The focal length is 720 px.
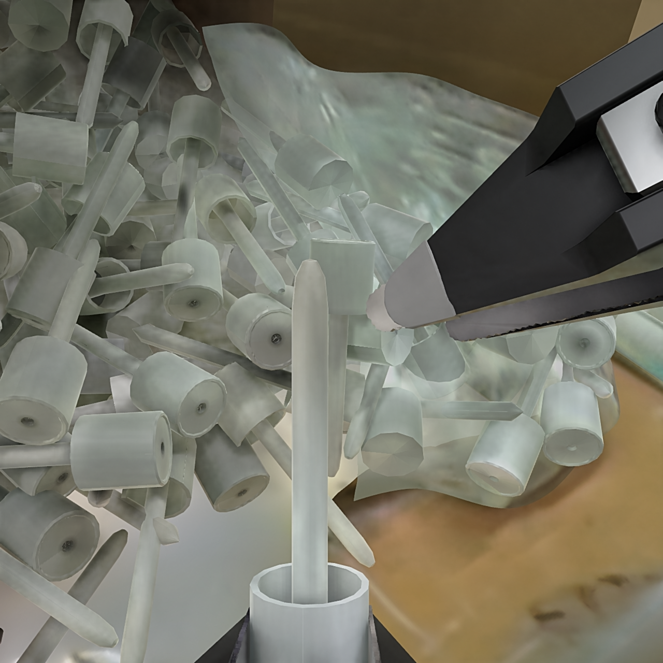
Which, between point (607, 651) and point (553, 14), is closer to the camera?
point (607, 651)

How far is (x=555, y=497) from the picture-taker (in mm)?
255

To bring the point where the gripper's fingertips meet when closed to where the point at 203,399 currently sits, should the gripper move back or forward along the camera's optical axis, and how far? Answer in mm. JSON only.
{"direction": "forward", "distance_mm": 83}

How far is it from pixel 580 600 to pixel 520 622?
2.3cm

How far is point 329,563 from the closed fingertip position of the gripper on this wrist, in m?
0.010

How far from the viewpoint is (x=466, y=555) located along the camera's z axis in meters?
0.231

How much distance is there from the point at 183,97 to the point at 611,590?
9.05 inches

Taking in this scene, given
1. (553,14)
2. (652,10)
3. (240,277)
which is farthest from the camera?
(652,10)

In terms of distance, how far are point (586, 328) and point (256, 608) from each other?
0.552ft

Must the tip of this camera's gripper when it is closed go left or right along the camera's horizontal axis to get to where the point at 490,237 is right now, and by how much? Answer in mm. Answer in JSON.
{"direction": "right", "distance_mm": 23}

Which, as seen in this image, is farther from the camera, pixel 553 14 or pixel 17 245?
pixel 553 14

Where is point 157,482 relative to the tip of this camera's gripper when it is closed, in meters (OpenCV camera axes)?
(-0.040, -0.011, 0.057)

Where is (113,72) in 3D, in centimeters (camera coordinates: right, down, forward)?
(-8.5, -10.1, 28.2)

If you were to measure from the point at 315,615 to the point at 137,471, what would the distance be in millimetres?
85

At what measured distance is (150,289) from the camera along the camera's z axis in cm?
27.3

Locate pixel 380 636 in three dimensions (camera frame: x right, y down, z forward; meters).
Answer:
(0.007, 0.046, 0.109)

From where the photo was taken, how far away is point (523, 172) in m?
0.083

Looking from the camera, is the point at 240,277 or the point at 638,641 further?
the point at 240,277

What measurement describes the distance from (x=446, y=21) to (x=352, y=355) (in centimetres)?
19.8

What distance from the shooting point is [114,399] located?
0.218m

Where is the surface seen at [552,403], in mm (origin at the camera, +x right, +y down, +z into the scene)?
(74, 24, 240)

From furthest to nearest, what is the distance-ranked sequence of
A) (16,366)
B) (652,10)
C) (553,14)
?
1. (652,10)
2. (553,14)
3. (16,366)

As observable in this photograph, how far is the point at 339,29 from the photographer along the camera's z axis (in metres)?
0.347

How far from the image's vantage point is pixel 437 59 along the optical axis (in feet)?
1.153

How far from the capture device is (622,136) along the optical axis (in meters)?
0.072

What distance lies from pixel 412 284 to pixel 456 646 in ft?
0.487

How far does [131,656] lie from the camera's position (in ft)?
0.545
